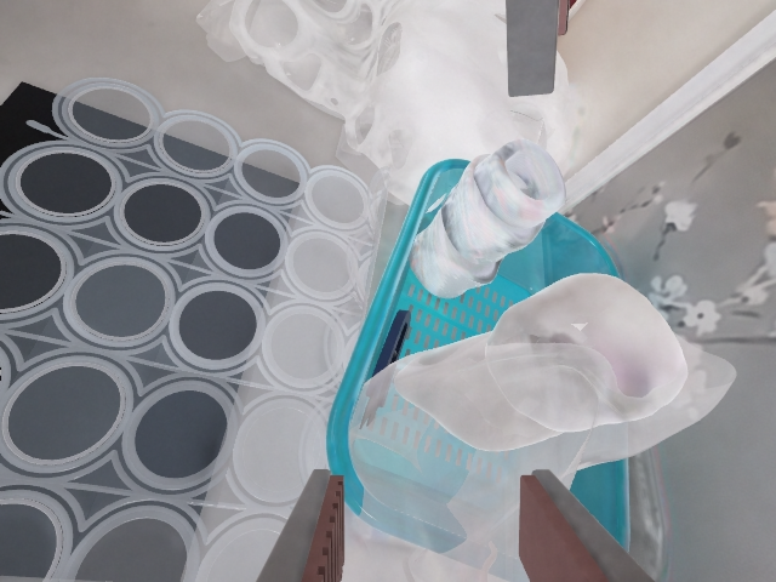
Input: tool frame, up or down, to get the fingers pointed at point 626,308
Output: Up
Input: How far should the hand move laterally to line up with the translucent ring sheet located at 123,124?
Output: 8.7 in to the left
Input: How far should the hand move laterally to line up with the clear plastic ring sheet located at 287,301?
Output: 3.5 in to the left
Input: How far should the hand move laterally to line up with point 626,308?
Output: 4.6 in to the right
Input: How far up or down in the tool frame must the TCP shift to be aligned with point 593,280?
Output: 1.9 in up
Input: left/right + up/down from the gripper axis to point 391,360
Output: 0.3 in to the left / 0.7 in down
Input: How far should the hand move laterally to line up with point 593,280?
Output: 4.2 in to the right
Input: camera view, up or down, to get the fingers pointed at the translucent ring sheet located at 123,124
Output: Up
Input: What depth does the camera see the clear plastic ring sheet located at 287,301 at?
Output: 12.3 in
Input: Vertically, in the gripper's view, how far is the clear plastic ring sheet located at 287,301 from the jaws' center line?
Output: 1.1 in up
